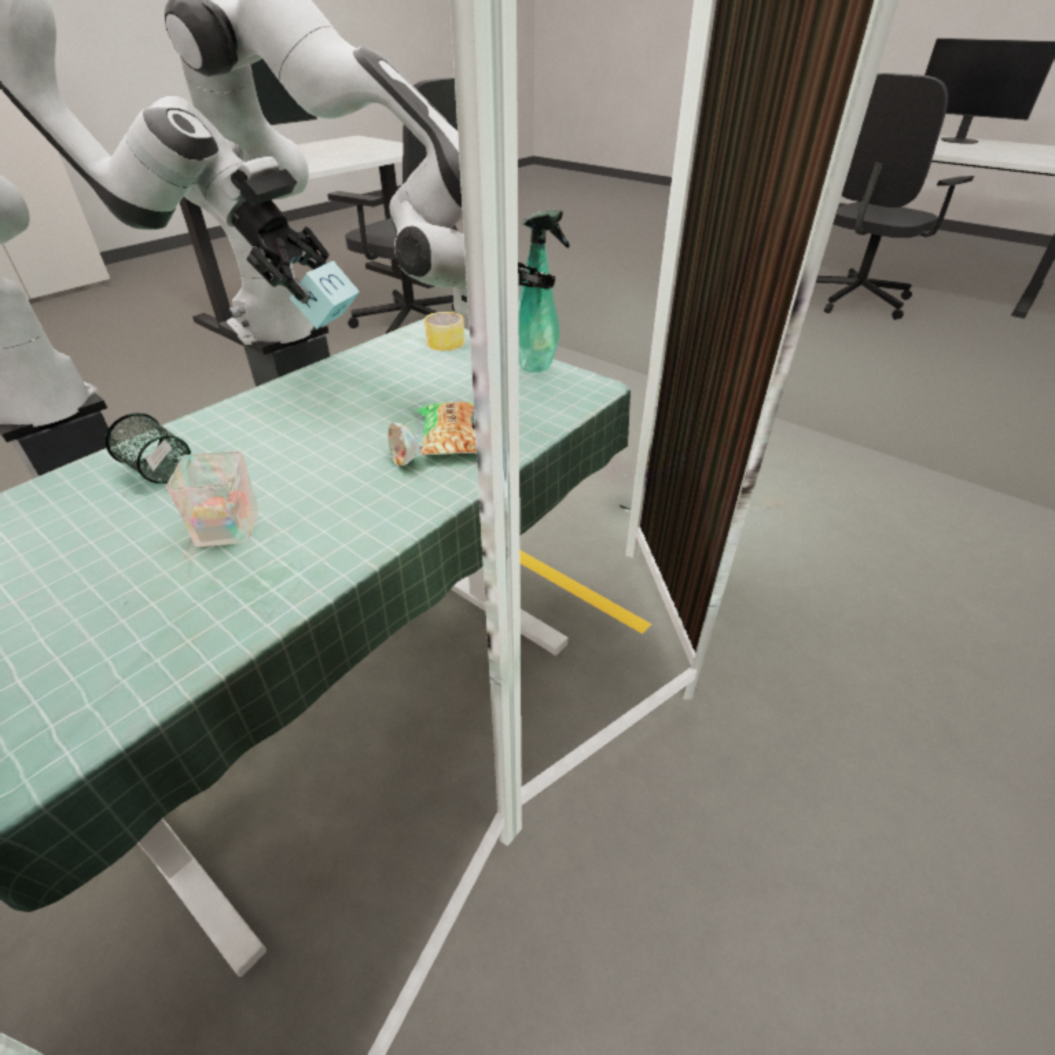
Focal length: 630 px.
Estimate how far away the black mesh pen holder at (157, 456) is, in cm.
97.6
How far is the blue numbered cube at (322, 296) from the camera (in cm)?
107.2
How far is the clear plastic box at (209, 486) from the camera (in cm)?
89.8
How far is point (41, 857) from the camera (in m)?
0.635
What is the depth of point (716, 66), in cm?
116.7
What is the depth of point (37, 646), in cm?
76.3
